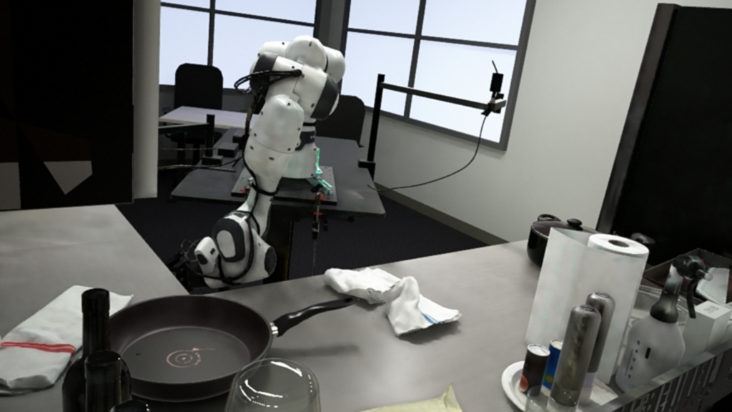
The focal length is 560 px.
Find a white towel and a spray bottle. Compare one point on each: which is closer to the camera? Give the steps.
White towel: at (403, 319), depth ≈ 124.2 cm
Spray bottle: at (641, 357), depth ≈ 109.3 cm
Depths: 109.3 < 124.2
Answer: spray bottle
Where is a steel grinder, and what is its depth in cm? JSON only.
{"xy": [570, 357], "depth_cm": 96.7}
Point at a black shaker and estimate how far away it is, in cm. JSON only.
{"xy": [536, 365], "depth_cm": 105.2}
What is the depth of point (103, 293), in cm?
63.4
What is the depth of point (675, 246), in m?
1.921
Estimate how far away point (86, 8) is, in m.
0.297
